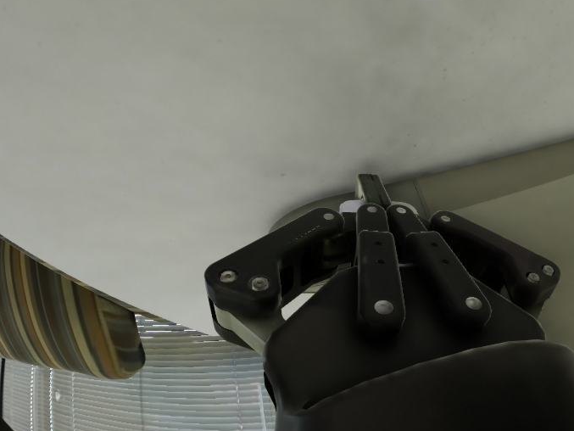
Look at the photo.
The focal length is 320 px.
Ignoring sideways offset, the surface at column 517, row 166 is ahead of the fingertips along the approach axis by 0.006 m.
From the end effector fingertips to the surface at column 225, row 227 it is 0.092 m.
The left/right gap between the gripper fingers and the surface at column 418, row 183 measures 0.033 m to the right.
Looking through the camera, the surface at column 418, row 183 is about 0.175 m away.
The lateral and vertical move bringing the gripper in line with the surface at column 517, row 166 is 0.101 m to the right and 0.014 m up.
